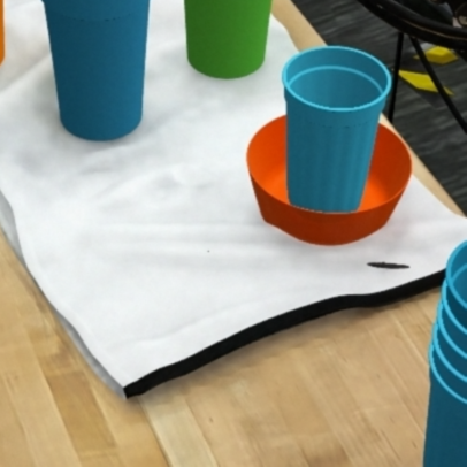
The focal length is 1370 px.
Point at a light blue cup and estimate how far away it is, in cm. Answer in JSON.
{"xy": [316, 122], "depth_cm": 93.5}
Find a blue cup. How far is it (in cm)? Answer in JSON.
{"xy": [113, 21], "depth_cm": 100.6}
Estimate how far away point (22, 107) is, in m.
1.089
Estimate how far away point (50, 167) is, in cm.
105.8
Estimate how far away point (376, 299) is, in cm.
94.7
